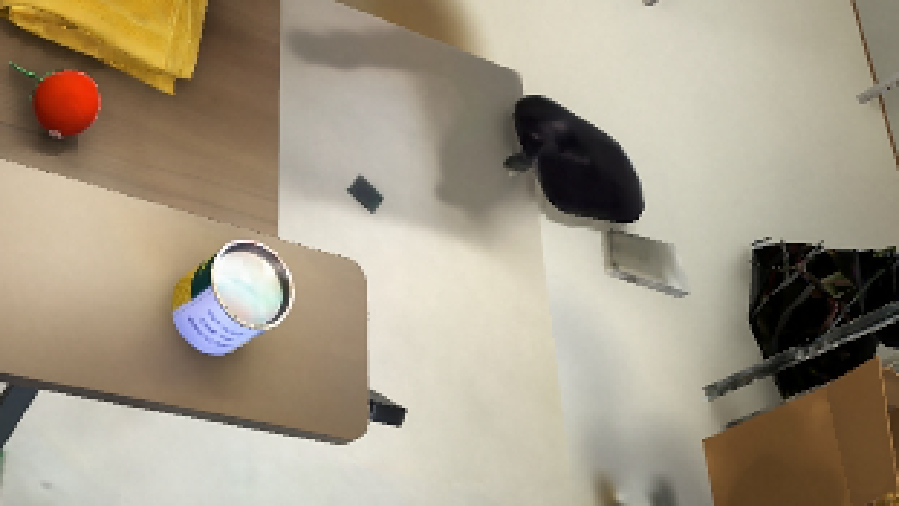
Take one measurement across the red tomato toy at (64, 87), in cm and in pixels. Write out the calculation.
Real span ≈ 4.6 cm
Endpoints: (32, 103), (86, 77)
Span in pixels = sqrt((86 - 32)^2 + (103 - 77)^2) = 60 px
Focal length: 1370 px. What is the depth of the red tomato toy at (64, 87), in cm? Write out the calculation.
Distance from the camera = focal length * real span / span in pixels = 1370 * 4.6 / 60 = 105.0 cm
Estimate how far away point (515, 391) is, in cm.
232.4
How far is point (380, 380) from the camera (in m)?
2.140
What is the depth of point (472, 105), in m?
2.598
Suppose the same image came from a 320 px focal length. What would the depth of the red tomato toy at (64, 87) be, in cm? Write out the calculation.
Distance from the camera = focal length * real span / span in pixels = 320 * 4.6 / 60 = 24.5 cm
